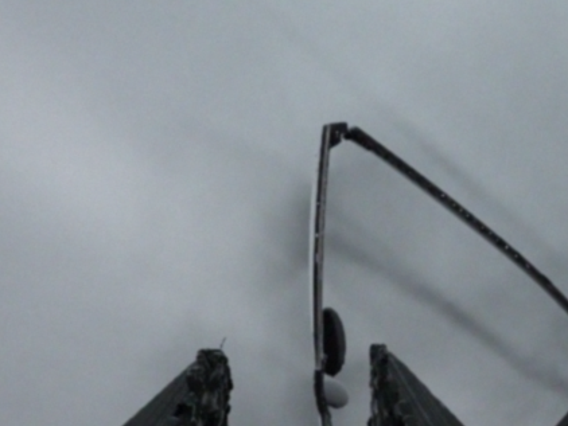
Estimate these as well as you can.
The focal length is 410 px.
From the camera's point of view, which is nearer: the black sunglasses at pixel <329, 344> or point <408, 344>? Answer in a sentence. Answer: In the depth comparison of the black sunglasses at pixel <329, 344> and point <408, 344>, the closer one is the black sunglasses at pixel <329, 344>.
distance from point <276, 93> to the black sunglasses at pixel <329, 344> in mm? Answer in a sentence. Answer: Measured in 3D, the distance from point <276, 93> to the black sunglasses at pixel <329, 344> is 88 mm.
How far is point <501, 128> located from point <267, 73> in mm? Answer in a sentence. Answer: A string stretched from point <501, 128> to point <267, 73> would measure 88 mm.
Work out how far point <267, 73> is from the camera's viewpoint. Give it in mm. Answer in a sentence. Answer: The range from the camera to point <267, 73> is 145 mm.
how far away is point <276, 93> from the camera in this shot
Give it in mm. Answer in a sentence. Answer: In this image, the depth of point <276, 93> is roughly 146 mm.
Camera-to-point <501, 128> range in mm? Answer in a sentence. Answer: The distance between the camera and point <501, 128> comes out to 145 mm.
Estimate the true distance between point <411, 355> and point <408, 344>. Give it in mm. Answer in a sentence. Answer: As the crow flies, point <411, 355> to point <408, 344> is 5 mm.
